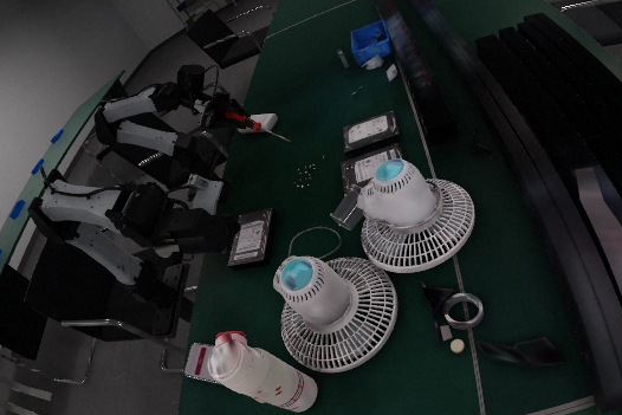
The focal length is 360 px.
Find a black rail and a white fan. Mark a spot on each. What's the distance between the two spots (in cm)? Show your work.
Black rail: pixel (557, 215), depth ~ 50.8 cm
White fan: pixel (317, 300), depth ~ 52.0 cm
Gap in the image plane ~ 40.9 cm
Depth gap = 52.0 - 50.8 = 1.2 cm
Distance = sqrt(gap in the image plane**2 + depth gap**2) = sqrt(40.9**2 + 1.2**2) = 40.9 cm
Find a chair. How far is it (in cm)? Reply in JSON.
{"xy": [4, 318], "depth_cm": 143.9}
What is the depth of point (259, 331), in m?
0.69
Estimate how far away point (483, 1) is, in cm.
109.9
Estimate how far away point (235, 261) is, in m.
0.80
